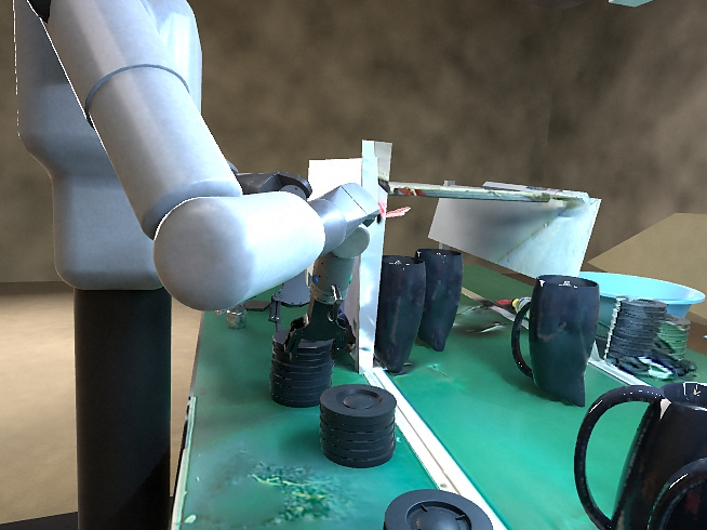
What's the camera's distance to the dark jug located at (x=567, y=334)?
approx. 37.3 in

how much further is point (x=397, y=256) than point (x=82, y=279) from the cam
approx. 19.3 in

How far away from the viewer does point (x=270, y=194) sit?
approx. 19.0 in

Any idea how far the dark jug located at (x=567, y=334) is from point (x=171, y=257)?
approx. 30.5 in

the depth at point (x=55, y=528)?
approx. 64.0 in

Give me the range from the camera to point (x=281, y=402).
approx. 36.7 in

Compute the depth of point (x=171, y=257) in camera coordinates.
approx. 15.4 in

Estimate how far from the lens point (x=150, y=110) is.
approx. 16.4 in

